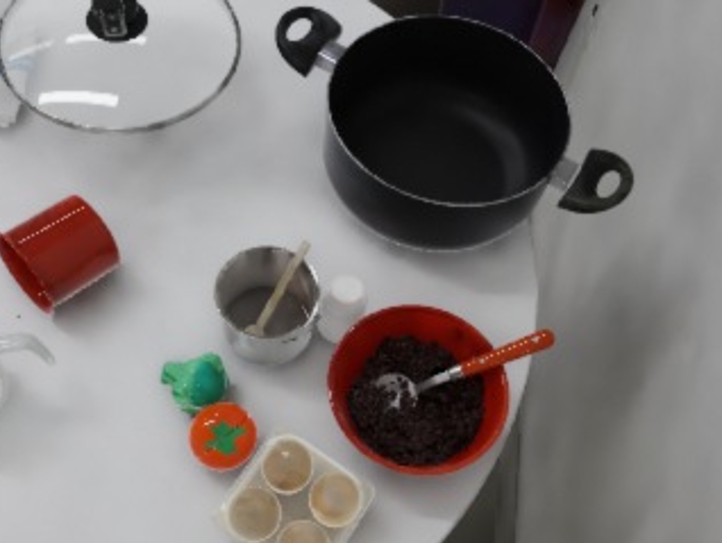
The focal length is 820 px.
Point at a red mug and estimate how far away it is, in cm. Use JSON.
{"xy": [55, 246], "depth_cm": 72.6}
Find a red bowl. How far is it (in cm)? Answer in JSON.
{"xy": [462, 346], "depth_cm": 76.2}
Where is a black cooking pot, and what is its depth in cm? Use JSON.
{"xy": [452, 105], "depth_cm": 93.5}
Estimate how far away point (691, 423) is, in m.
0.816
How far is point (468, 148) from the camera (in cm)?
91.4
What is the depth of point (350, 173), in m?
0.783
